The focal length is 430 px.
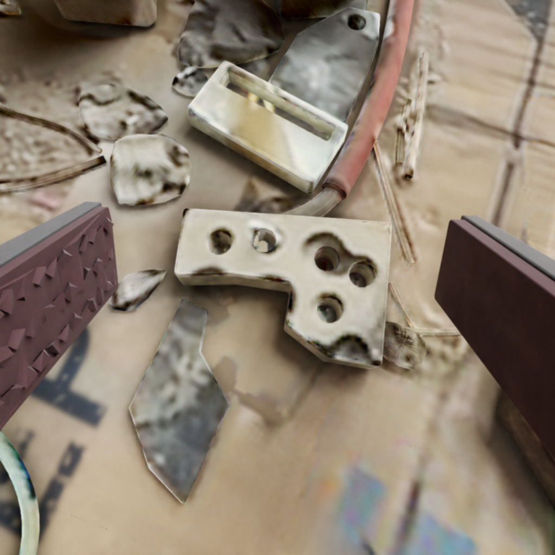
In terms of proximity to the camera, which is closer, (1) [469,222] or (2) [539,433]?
(2) [539,433]

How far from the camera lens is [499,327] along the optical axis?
7.1 centimetres

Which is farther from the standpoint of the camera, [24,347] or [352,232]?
[352,232]

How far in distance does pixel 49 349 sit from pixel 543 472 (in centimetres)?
11.0

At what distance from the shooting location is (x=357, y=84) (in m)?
0.13

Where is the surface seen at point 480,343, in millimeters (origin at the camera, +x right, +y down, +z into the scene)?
(37, 12, 78)

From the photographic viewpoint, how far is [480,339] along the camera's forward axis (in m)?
0.08

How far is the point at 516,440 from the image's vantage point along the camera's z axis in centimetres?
10.6

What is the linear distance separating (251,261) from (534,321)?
6.4 centimetres

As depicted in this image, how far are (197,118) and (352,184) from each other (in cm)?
4.9

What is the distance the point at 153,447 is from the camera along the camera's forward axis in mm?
105

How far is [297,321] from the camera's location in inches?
4.10

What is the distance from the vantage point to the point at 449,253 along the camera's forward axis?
0.305ft

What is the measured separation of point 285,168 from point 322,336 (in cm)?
4.9

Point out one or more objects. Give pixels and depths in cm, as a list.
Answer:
- pale green ring (27, 532): 9.8 cm
- cream block (329, 269): 11.7 cm

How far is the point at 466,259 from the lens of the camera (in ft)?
0.28

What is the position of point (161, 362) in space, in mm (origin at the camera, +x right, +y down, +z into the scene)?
(-30, 22, 111)

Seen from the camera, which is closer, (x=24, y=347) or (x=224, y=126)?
(x=24, y=347)
